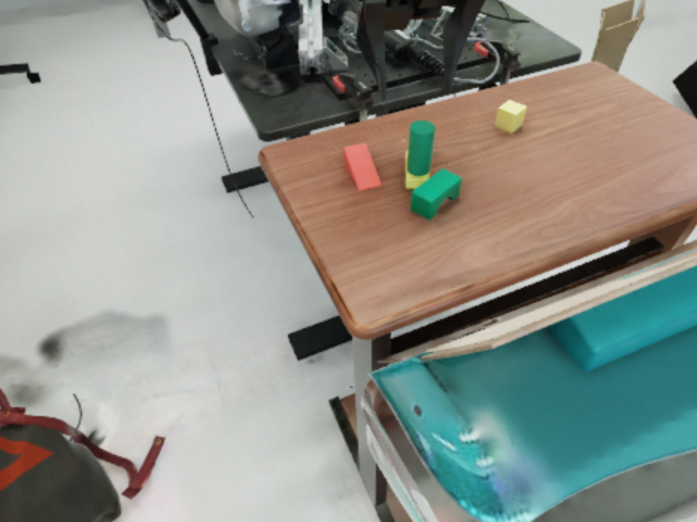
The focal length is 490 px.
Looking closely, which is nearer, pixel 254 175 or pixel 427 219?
pixel 427 219

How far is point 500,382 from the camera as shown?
0.43m

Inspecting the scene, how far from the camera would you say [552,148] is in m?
0.66

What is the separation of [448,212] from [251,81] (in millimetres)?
449

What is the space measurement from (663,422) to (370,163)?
418 mm

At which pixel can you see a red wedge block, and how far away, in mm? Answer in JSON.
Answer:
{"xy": [363, 160], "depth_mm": 630}

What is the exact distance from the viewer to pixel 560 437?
39.3 cm

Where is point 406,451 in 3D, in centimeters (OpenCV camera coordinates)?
(6.4, 20.8, 52.9)

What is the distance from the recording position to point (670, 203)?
57.9 centimetres

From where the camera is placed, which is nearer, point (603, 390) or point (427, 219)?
point (603, 390)

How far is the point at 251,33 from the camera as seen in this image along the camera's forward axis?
0.81 meters

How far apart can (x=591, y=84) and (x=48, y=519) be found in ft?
4.02

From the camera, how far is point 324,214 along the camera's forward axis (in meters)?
0.59

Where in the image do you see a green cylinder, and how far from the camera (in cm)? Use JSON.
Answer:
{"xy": [423, 146], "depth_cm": 57.4}

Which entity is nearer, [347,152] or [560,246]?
[560,246]

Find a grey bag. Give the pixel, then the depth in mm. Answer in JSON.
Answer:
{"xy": [2, 476], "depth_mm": 872}

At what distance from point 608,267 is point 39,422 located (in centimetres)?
104.5

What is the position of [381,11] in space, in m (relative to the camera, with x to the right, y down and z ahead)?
(0.033, -0.246, 0.488)

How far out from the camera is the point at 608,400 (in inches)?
16.27

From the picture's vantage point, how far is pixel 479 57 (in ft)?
2.77
